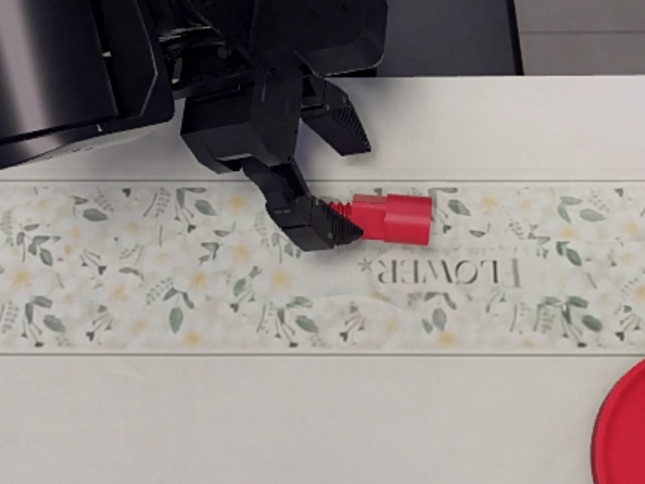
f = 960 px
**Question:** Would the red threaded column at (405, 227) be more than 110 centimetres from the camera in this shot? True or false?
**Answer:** false

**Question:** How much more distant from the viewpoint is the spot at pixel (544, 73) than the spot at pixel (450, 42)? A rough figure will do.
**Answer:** around 33 centimetres

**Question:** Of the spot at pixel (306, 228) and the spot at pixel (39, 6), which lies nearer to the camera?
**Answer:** the spot at pixel (39, 6)

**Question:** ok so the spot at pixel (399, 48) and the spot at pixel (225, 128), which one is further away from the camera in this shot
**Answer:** the spot at pixel (399, 48)

